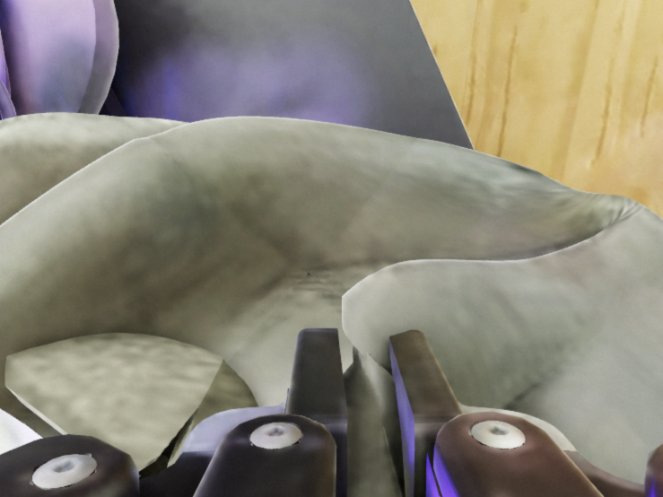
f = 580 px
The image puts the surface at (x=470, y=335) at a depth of 0.107 m.
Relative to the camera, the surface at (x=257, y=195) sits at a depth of 0.148 m.
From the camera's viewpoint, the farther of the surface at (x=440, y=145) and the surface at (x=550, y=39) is the surface at (x=550, y=39).
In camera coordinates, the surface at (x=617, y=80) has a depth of 0.910 m.
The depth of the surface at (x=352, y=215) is 0.157 m.
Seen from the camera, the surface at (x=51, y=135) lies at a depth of 0.154 m.
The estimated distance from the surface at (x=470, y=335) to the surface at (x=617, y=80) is 0.948 m.
